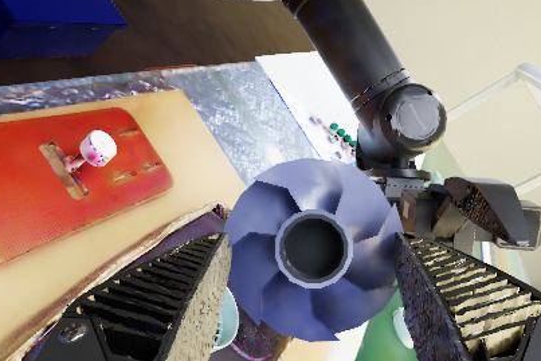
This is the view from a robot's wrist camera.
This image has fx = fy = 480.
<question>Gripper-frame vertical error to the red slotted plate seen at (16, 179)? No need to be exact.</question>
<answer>It's 7 cm down in the gripper's frame.</answer>
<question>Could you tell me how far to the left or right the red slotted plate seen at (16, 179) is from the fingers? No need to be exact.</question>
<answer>22 cm left, roughly.</answer>
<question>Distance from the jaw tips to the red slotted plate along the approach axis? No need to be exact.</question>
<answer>About 19 cm along the axis.</answer>
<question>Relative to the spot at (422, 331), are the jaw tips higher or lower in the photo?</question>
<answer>The jaw tips are higher in the photo.</answer>
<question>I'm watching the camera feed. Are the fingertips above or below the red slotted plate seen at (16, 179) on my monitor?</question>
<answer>In the picture, the fingertips are below the red slotted plate seen at (16, 179).</answer>
